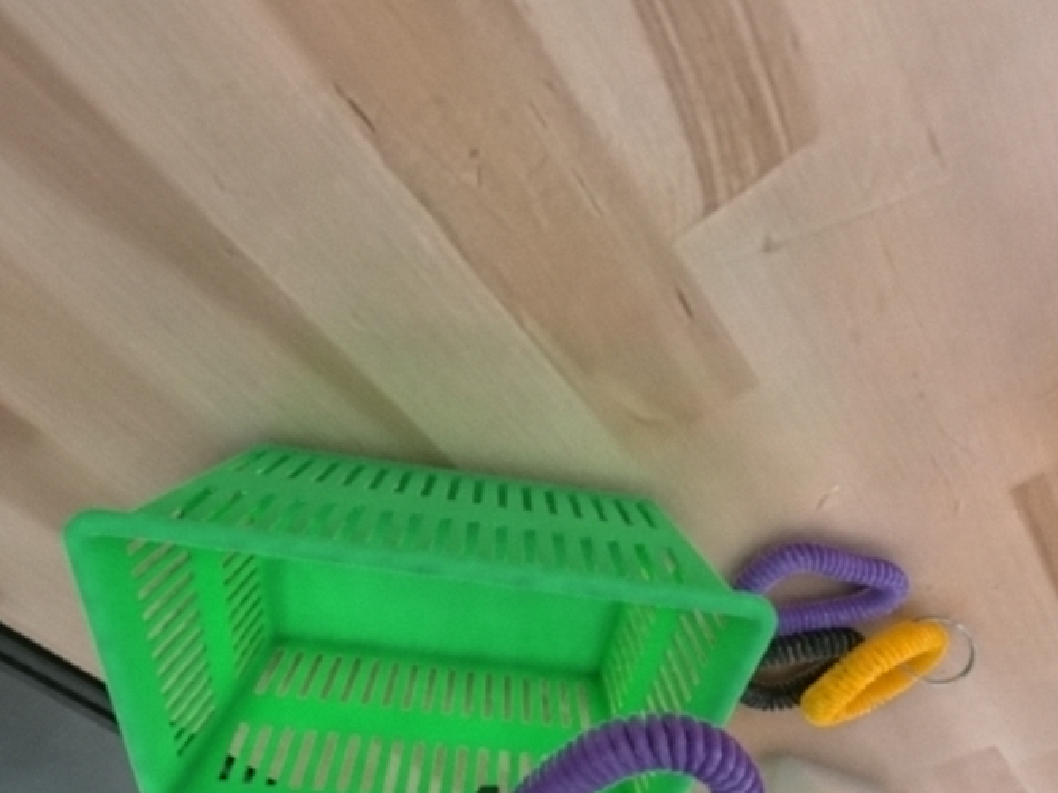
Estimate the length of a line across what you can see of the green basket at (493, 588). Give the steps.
Physical size ≈ 15.6 cm
Edge pixels: (87, 619), (747, 681)
Size in pixels = √((747 − 87)² + (681 − 619)²) = 663 px
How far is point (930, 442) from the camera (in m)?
0.173
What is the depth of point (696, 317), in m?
0.155
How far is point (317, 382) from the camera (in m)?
0.165
